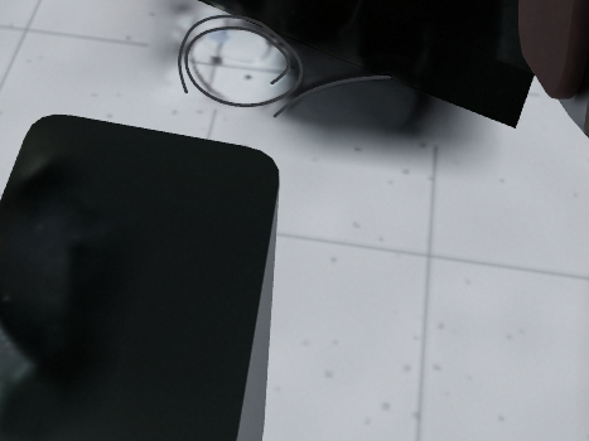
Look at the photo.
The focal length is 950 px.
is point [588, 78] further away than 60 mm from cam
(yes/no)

yes

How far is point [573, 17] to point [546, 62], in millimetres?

13 mm

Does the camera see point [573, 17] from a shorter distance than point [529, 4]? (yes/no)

yes

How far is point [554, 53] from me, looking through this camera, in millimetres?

125 mm

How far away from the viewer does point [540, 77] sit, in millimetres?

132 mm

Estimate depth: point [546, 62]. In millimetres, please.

129 mm

